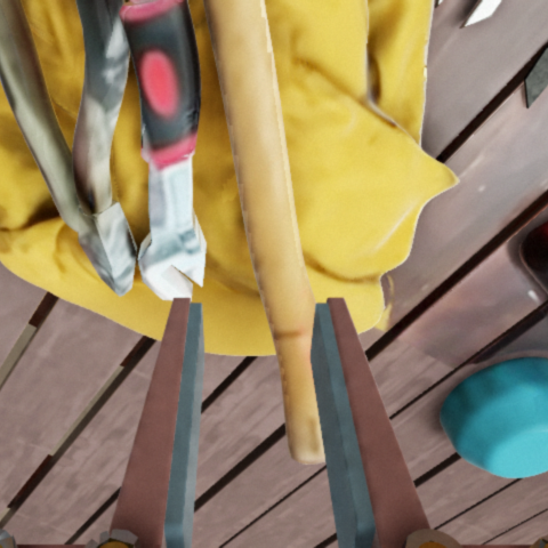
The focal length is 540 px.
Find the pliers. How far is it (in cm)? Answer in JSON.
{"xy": [94, 219], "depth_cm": 23.6}
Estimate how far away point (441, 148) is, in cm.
30.5
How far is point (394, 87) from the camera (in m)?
0.265
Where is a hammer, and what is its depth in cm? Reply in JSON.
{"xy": [247, 125], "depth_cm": 20.3}
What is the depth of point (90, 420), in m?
0.441
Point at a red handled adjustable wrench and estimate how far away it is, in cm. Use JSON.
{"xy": [160, 61], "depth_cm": 19.7}
